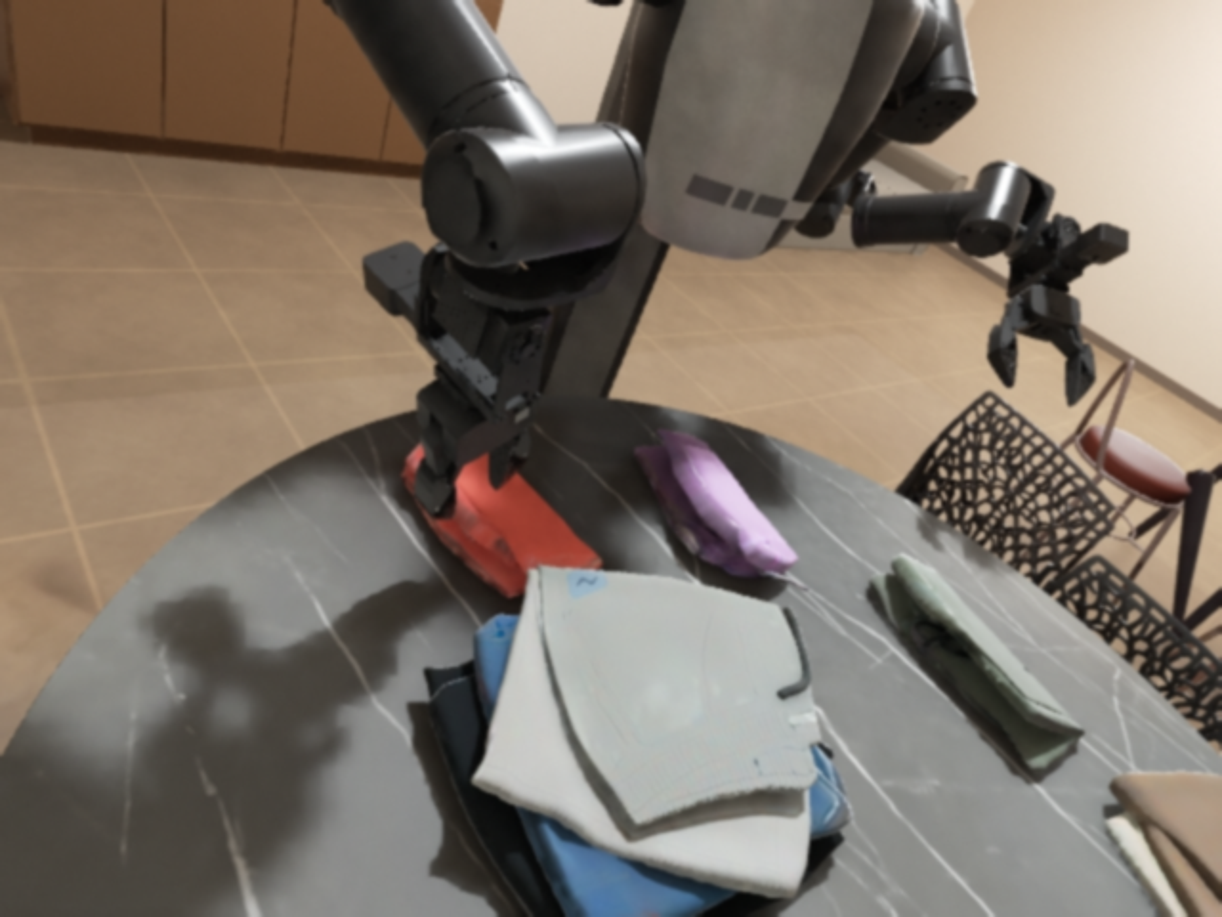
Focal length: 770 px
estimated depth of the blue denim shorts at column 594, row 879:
52 cm.
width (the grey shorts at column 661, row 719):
26 cm.
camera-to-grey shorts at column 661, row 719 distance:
61 cm.
